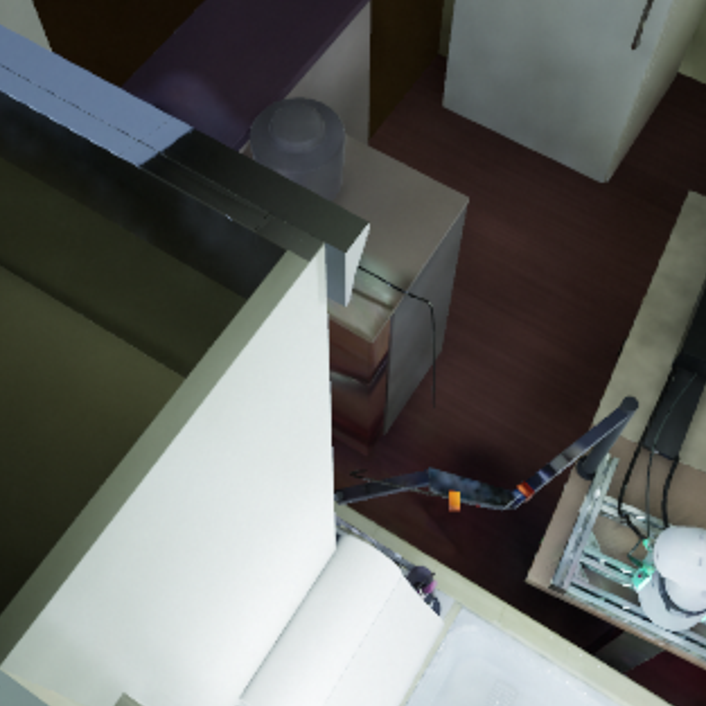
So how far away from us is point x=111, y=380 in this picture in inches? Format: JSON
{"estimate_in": 39.9}
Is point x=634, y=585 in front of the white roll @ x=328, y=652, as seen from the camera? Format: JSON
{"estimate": false}
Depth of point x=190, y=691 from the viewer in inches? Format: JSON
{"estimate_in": 38.6}
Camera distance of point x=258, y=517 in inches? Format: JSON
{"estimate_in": 33.8}
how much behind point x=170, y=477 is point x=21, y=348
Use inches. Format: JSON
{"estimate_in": 16.9}
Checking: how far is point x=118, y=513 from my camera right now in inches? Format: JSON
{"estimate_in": 21.8}
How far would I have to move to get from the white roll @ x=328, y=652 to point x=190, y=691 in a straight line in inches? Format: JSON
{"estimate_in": 13.1}
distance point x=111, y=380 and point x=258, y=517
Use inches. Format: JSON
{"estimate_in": 10.3}
